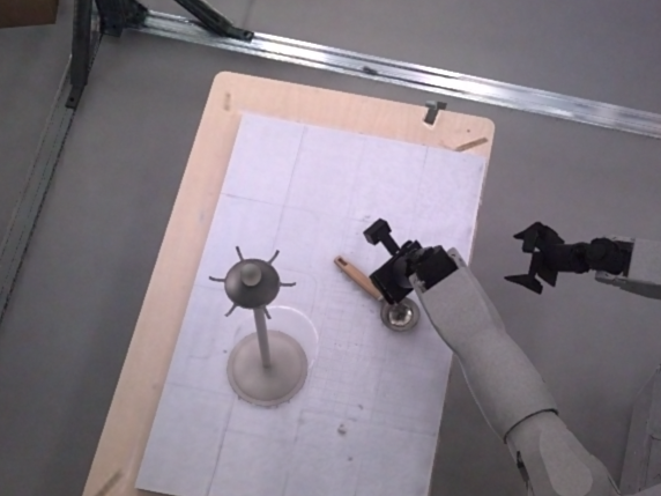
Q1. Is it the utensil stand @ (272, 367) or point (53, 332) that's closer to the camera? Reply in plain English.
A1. The utensil stand @ (272, 367).

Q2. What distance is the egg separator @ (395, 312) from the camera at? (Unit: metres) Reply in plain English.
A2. Close to 2.00 m.

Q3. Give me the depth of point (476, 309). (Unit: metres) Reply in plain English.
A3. Close to 1.68 m.

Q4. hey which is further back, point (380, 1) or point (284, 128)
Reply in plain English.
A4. I'd go with point (380, 1).

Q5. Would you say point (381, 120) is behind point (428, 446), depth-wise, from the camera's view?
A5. yes

